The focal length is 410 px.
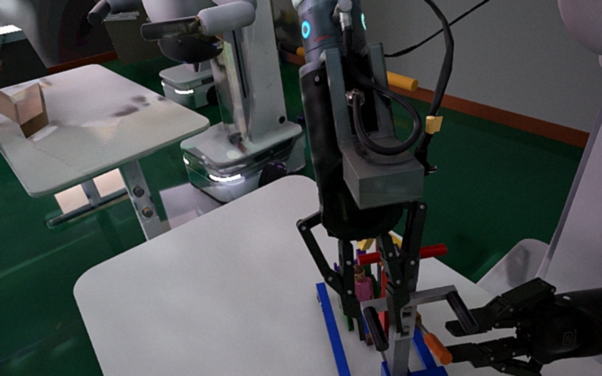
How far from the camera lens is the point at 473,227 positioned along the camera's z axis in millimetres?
1974

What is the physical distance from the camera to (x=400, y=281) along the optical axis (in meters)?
0.372

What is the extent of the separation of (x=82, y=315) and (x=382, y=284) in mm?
587

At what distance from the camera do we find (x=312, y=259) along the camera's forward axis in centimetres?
83.2

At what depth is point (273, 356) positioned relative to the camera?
65.8cm

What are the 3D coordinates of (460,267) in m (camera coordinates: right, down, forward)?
(0.694, 0.346, 1.771)

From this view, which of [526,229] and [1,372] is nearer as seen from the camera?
[1,372]

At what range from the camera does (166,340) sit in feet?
2.301

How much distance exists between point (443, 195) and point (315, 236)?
1511mm

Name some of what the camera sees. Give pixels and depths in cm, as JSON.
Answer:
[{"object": "handle", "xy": [454, 298], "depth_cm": 42.3}, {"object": "orange-brown handled rod", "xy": [434, 344], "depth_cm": 42.8}, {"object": "red cylinder", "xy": [431, 248], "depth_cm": 41.7}]

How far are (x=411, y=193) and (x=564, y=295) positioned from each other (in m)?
0.320

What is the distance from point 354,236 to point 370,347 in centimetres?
37.1

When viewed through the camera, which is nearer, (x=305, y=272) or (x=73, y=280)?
(x=305, y=272)

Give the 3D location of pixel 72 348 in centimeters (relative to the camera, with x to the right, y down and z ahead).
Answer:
(-89.5, 63.1, 159.3)

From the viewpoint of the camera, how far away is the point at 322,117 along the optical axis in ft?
1.113

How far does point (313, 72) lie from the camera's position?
33.7 cm

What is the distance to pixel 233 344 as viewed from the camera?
684mm

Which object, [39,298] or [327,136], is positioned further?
[39,298]
